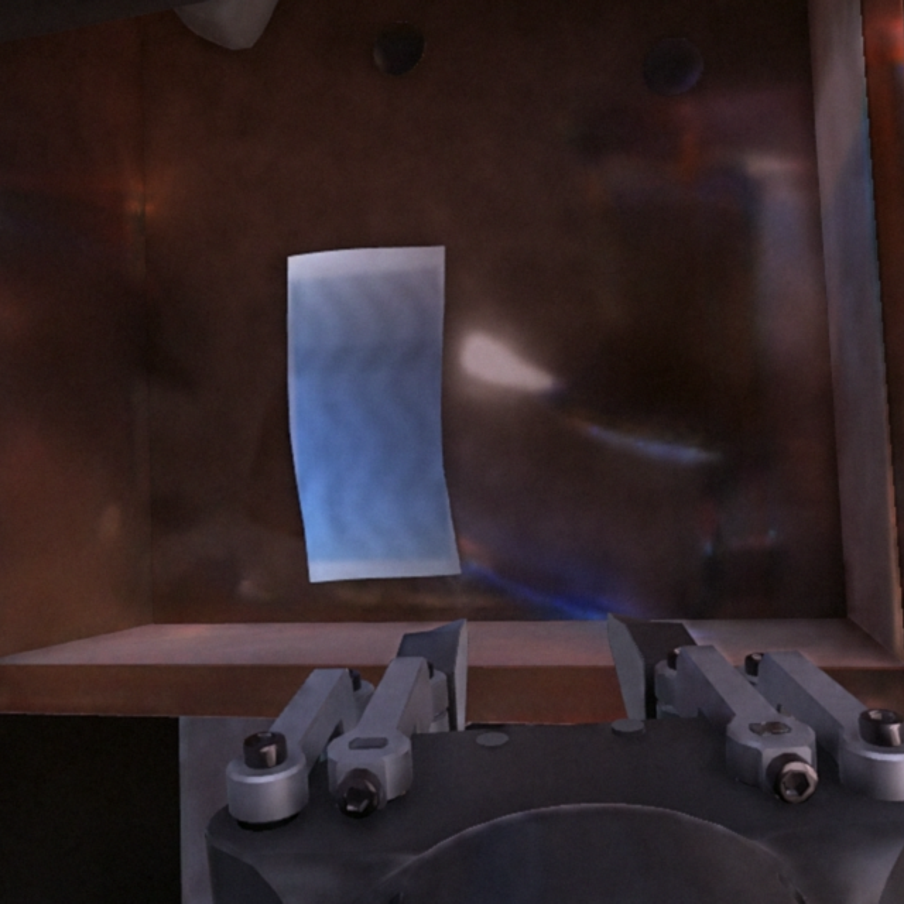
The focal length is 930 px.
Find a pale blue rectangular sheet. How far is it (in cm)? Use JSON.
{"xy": [394, 497], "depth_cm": 41.0}
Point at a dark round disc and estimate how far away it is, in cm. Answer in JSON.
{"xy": [667, 65], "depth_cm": 39.1}
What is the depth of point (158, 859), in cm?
102.4
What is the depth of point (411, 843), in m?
0.11
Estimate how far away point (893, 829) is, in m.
0.10
